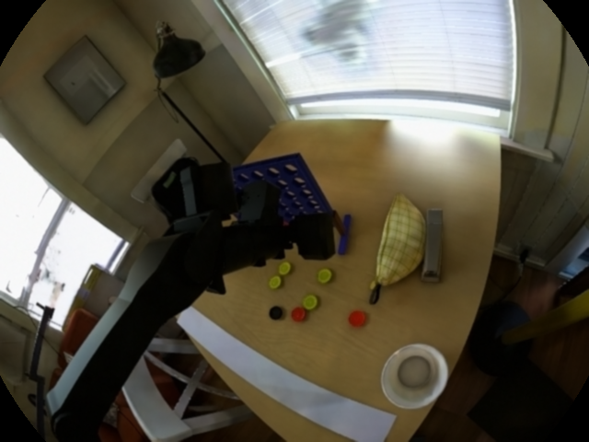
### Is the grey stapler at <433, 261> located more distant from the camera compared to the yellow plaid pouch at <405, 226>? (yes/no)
no

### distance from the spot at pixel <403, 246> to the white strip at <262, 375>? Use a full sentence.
As the crow flies, the spot at pixel <403, 246> to the white strip at <262, 375> is 38.9 cm.

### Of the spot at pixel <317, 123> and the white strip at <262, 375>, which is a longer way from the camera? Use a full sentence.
Comparing how far the spot at pixel <317, 123> and the white strip at <262, 375> are from the camera, the farther is the spot at pixel <317, 123>.

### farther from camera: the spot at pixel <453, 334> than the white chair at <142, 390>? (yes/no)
no

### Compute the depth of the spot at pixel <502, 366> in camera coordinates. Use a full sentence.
The spot at pixel <502, 366> has a depth from the camera of 55.5 cm.

